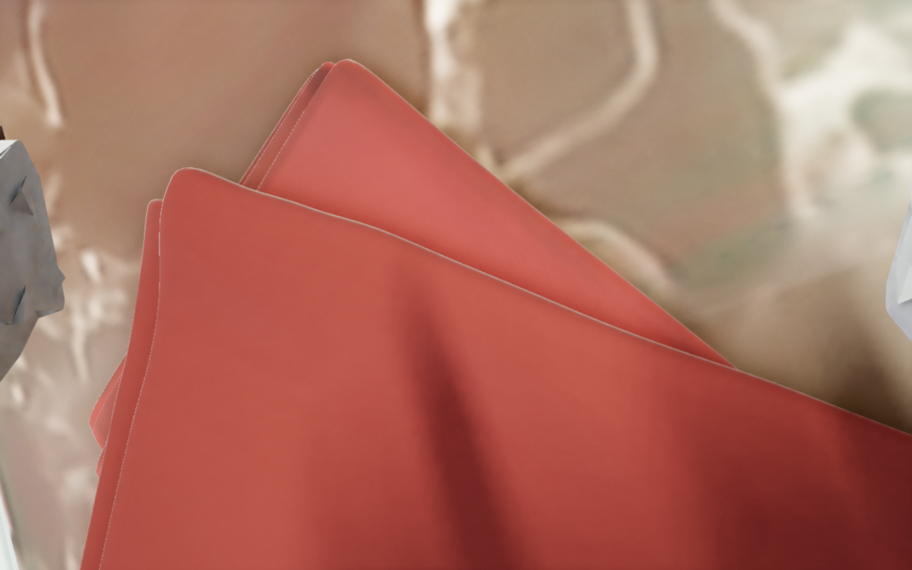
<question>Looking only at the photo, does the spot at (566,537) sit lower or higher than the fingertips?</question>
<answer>lower</answer>
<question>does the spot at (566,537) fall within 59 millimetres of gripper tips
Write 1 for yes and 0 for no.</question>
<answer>0</answer>
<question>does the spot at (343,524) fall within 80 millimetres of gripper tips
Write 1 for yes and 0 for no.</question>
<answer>0</answer>
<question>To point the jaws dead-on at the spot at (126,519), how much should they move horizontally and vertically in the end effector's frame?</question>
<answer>85 millimetres left / 130 millimetres down</answer>
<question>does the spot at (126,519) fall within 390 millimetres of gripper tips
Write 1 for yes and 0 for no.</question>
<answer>1</answer>
